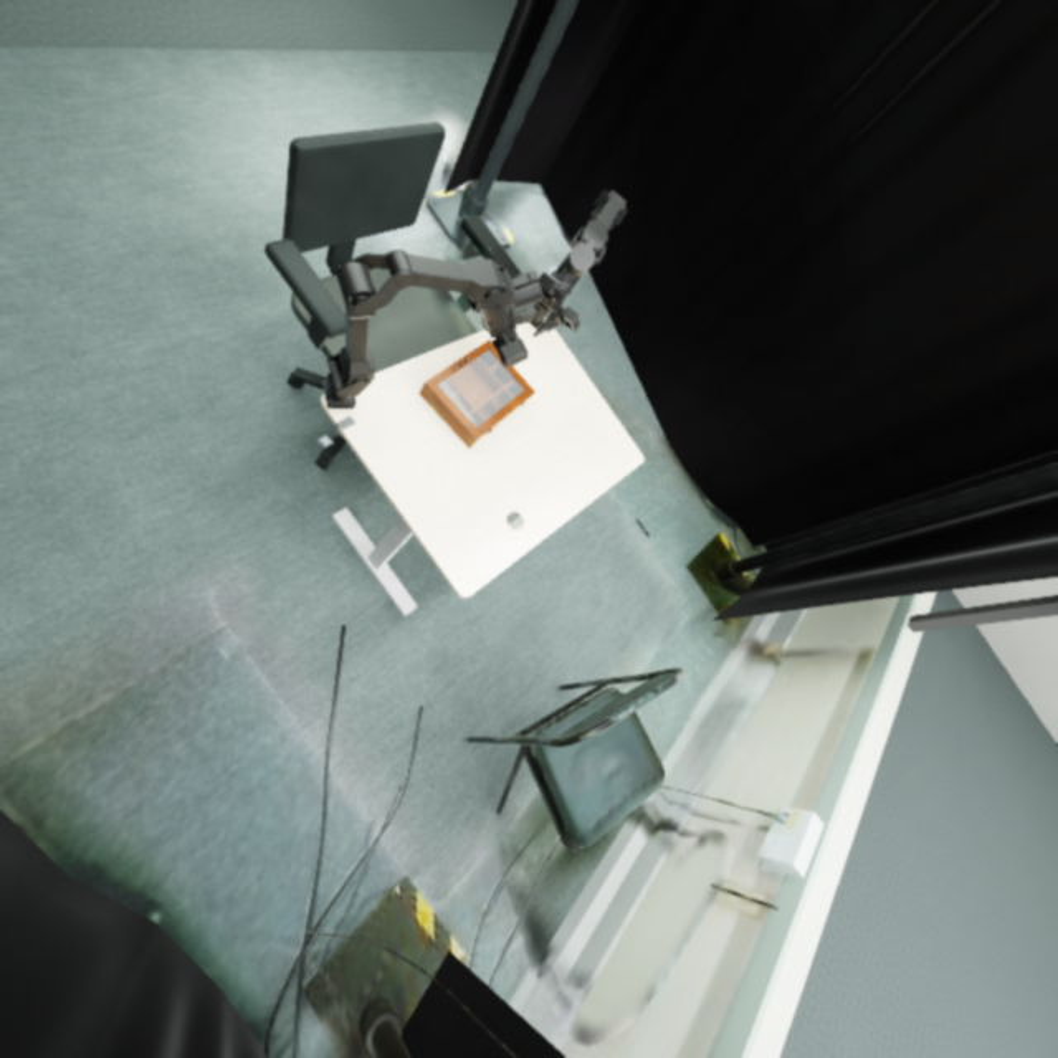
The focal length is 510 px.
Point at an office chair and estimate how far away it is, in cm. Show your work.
Location: (331, 172)
Opposite edges: (303, 325), (371, 129)
Apparent span = sqrt((371 - 303)**2 + (325 - 129)**2) = 207 px
Actual span ~ 50.5 cm
Distance = focal length * actual span / apparent span = 510 * 50.5 / 207 = 124.4 cm
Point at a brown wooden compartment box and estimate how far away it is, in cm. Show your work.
Location: (460, 399)
Opposite edges: (453, 363), (502, 422)
Apparent span = sqrt((502 - 453)**2 + (422 - 363)**2) = 77 px
Actual span ~ 19.9 cm
Distance = focal length * actual span / apparent span = 510 * 19.9 / 77 = 131.8 cm
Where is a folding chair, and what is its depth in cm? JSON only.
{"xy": [597, 756], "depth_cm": 152.0}
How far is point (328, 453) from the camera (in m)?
1.804
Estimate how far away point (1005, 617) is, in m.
1.799
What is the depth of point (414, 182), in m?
1.427
